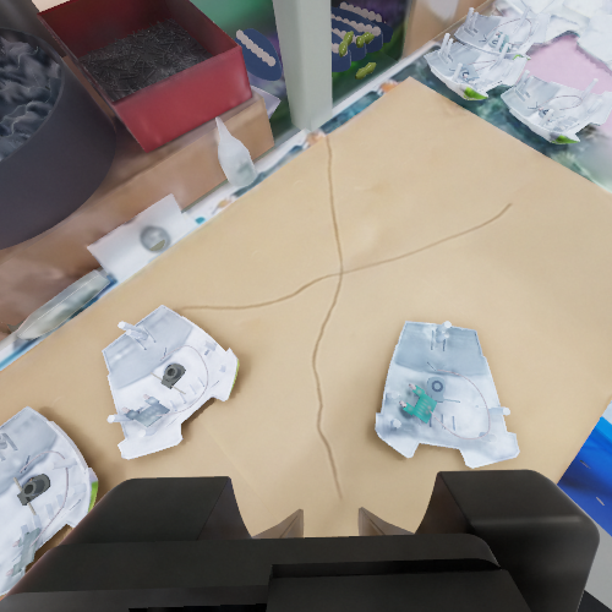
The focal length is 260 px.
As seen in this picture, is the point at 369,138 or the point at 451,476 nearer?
the point at 451,476

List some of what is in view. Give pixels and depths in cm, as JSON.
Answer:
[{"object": "dark round tub", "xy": [47, 181], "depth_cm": 24.2}, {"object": "plastic shell", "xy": [564, 110], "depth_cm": 30.4}]

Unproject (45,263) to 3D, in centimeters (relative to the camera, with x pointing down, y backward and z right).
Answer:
(-3.5, -27.7, -23.6)

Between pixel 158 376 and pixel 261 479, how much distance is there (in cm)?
12.5

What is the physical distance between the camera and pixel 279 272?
10.62 inches

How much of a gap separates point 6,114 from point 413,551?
41.5cm

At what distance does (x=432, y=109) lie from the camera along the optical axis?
13.11 inches

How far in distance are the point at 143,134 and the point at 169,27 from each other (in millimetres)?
182

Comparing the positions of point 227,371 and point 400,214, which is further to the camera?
point 400,214

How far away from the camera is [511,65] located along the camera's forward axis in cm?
31.7

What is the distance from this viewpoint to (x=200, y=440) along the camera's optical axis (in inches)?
8.64

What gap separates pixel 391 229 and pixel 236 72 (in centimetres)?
21.2

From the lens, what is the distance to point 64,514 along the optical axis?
204 mm

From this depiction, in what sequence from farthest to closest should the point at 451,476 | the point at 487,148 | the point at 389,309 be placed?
the point at 487,148 → the point at 389,309 → the point at 451,476

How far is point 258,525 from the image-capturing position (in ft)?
0.622

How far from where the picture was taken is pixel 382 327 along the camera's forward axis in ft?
0.767

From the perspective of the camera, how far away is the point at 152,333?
253 millimetres

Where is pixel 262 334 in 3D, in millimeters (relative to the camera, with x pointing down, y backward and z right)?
(30, -247, -36)
